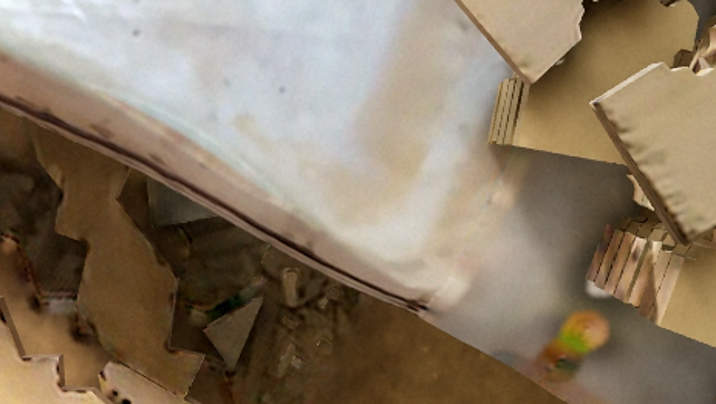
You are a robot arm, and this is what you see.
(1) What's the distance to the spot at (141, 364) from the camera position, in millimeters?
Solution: 687
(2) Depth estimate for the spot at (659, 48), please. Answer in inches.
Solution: 17.7
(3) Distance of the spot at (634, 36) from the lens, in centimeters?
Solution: 45.0
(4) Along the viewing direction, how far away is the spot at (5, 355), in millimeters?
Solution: 672
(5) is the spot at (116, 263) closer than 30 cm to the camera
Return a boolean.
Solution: False
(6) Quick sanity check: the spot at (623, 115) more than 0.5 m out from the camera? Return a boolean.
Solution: False
